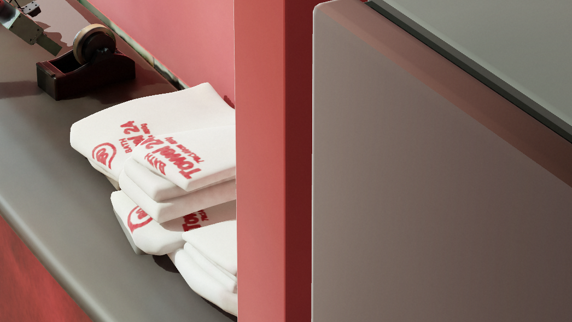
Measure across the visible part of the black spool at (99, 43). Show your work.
Actual span ≈ 7.1 cm
Edge pixels: (81, 51), (113, 39)
Apparent span = sqrt((113 - 81)^2 + (51 - 39)^2) = 34 px
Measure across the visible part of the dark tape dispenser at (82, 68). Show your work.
Actual span ≈ 19.9 cm
Edge pixels: (37, 82), (128, 56)
Apparent span = sqrt((128 - 37)^2 + (82 - 56)^2) = 95 px
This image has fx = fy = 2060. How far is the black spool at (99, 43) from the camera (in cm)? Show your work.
Distance = focal length * actual span / apparent span = 2060 * 7.1 / 34 = 430.2 cm
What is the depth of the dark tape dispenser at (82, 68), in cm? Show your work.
Distance = focal length * actual span / apparent span = 2060 * 19.9 / 95 = 431.5 cm
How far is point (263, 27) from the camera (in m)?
3.091
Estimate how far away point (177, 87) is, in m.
4.406
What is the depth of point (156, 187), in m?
3.681
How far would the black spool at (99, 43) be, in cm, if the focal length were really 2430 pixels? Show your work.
Distance = focal length * actual span / apparent span = 2430 * 7.1 / 34 = 507.4 cm
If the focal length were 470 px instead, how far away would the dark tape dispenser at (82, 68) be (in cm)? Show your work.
Distance = focal length * actual span / apparent span = 470 * 19.9 / 95 = 98.5 cm
